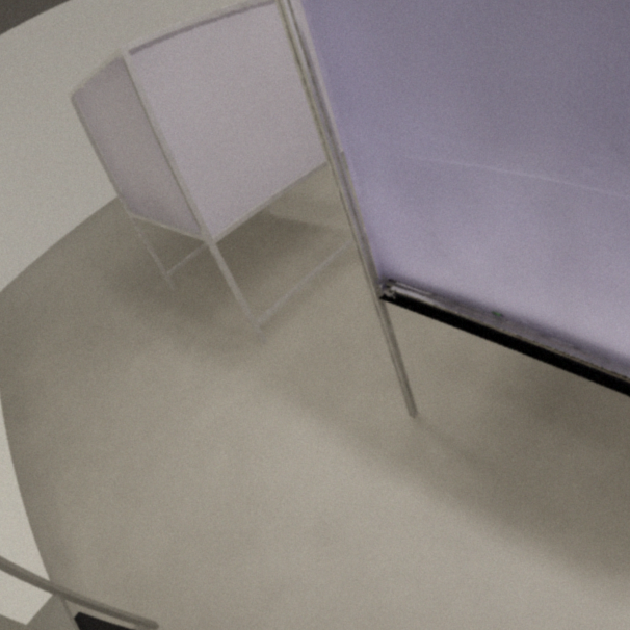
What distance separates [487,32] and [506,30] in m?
0.038

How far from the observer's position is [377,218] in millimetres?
1134

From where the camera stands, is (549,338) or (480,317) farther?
(480,317)

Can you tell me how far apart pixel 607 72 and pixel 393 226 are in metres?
0.696

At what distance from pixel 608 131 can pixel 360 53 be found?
0.539 metres

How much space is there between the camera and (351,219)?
113.8 centimetres

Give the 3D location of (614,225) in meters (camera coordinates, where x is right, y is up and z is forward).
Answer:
(0.535, 0.172, 0.617)

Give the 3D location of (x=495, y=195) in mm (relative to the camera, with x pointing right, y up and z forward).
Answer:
(366, 251, 795)

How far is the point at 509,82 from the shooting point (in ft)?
1.988

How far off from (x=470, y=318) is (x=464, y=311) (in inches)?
1.07

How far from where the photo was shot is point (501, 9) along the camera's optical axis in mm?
522

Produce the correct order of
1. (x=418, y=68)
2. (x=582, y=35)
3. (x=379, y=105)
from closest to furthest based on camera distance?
1. (x=582, y=35)
2. (x=418, y=68)
3. (x=379, y=105)

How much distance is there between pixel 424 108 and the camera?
78.2cm

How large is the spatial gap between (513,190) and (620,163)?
0.781 ft

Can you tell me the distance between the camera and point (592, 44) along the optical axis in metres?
0.451

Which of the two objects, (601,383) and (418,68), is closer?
(418,68)

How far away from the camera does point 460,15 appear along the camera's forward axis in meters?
0.582

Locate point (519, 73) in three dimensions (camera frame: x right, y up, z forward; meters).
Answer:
(0.331, 0.422, 0.581)

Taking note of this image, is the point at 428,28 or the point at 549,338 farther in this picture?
the point at 549,338

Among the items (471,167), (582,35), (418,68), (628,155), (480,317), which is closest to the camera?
(582,35)

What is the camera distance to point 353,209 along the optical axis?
1.136 metres

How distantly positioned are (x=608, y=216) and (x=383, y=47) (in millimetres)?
560

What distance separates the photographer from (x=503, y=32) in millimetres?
549
